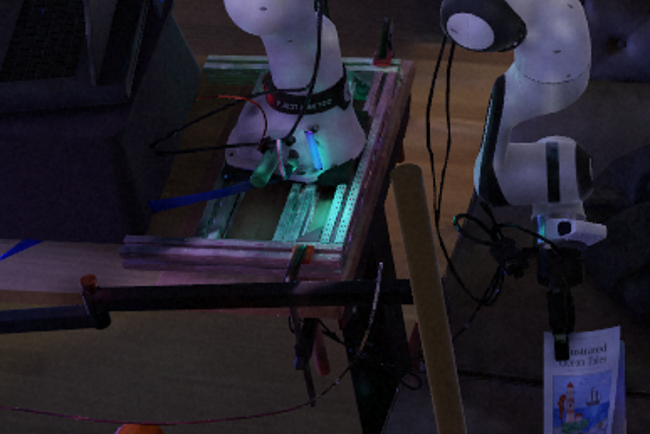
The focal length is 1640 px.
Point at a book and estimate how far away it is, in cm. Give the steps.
Pixel: (595, 399)
Endpoints: (544, 397), (624, 397)
Apparent size = 624 - 544 = 80 px
Real size ≈ 12.3 cm
Depth = focal length · real size / apparent size = 1640 · 12.3 / 80 = 252.2 cm
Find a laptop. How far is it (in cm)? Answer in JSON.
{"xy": [54, 51], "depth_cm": 252.0}
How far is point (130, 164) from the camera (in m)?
2.489
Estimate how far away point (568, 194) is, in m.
2.518
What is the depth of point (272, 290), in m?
2.058
